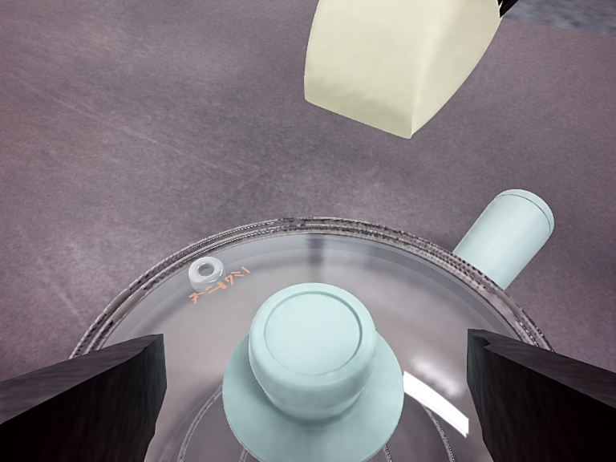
Question: Checking alignment with the surface at (342, 139): does the arm go left or right?
Answer: right

Question: Which direction, left or right, aligns the end effector with the surface at (442, 237)?
Answer: right

Question: Tool tip moves 13 cm along its heading. Still short of the surface at (173, 219) afterwards? (yes/no)
Answer: yes

